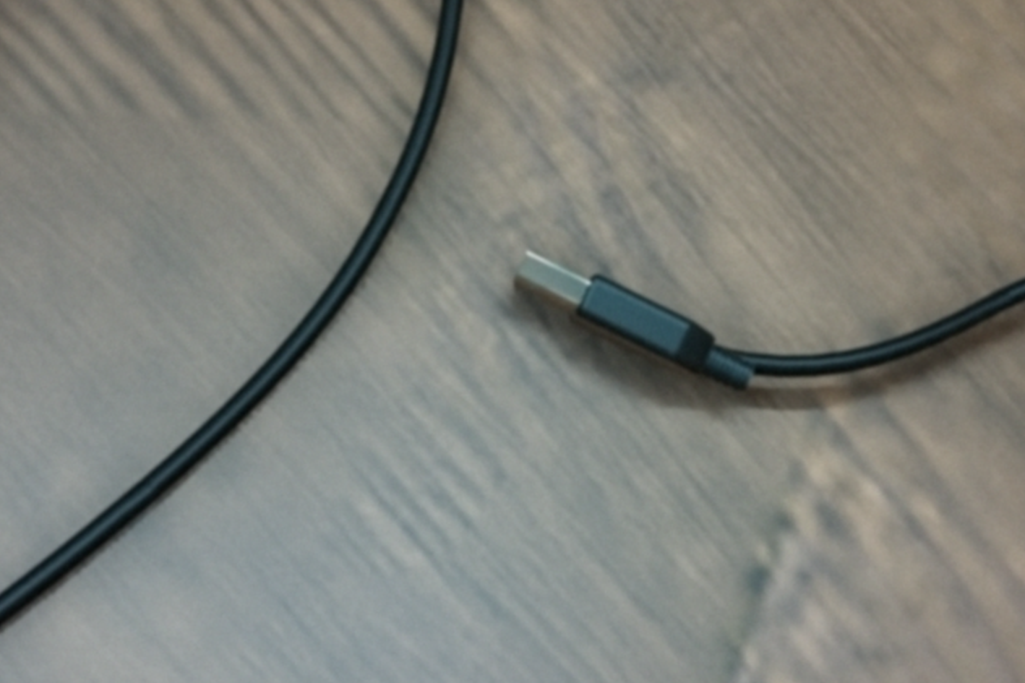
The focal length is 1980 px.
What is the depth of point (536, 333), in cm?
34.0
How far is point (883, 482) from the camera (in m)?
0.352
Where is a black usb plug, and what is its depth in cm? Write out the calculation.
Location: (607, 309)
Opposite edges: (520, 266), (750, 379)
Apparent size = √((750 − 520)² + (379 − 266)²) = 256 px
Actual size ≈ 4.3 cm
Distance = focal length × actual size ÷ apparent size = 1980 × 4.3 ÷ 256 = 33.3 cm
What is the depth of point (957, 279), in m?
0.374
